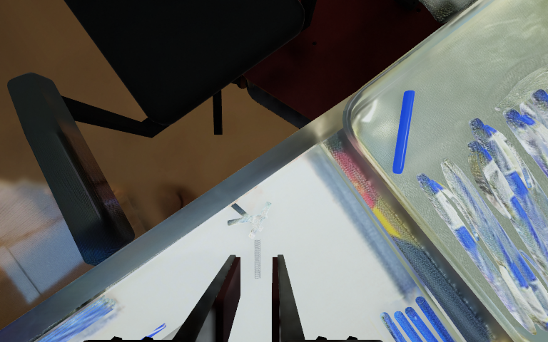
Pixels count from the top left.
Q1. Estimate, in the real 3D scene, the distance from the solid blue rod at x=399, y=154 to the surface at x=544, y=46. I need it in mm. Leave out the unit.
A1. 128

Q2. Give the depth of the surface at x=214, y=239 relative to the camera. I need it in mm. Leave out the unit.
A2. 145

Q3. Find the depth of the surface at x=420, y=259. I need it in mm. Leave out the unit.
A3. 148

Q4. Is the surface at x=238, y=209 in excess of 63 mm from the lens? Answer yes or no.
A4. yes

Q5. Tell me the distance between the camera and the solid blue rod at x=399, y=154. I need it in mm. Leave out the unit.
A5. 137

